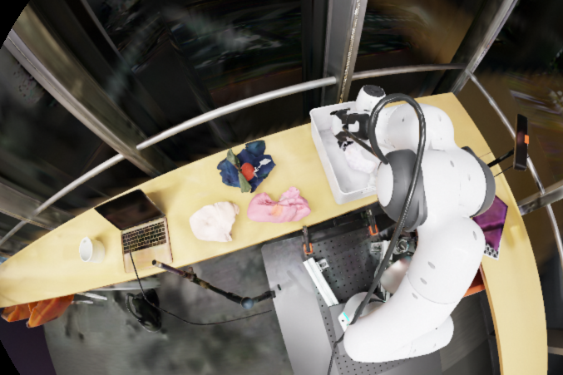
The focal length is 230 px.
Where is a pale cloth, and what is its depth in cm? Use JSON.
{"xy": [220, 217], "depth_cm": 82.3}
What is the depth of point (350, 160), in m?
0.94
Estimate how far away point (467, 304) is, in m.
1.38
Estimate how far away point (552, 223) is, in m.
0.68
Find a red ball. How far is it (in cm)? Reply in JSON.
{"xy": [249, 173], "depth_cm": 88.1}
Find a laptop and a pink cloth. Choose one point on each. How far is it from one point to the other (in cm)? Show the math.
Laptop: pixel (143, 240), depth ≈ 87.5 cm
Pink cloth: pixel (296, 209), depth ≈ 84.3 cm
Offset in the image plane ≈ 72.6 cm
Depth offset = 87.5 - 84.3 = 3.2 cm
Straight-line distance = sqrt(offset in the image plane^2 + depth offset^2) = sqrt(72.6^2 + 3.2^2) = 72.7 cm
